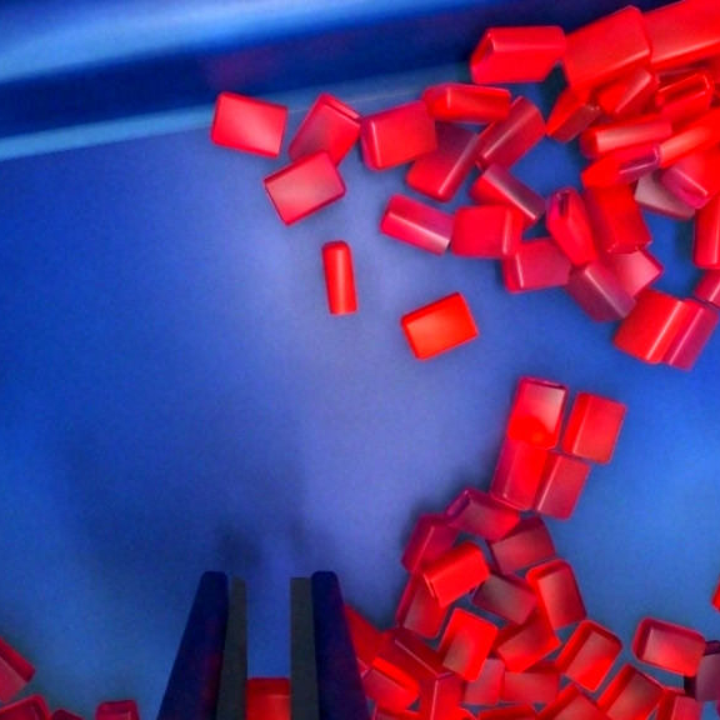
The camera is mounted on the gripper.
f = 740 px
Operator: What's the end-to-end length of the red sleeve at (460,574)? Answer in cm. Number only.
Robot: 1.2
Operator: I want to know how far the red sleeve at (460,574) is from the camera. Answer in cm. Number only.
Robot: 13.2
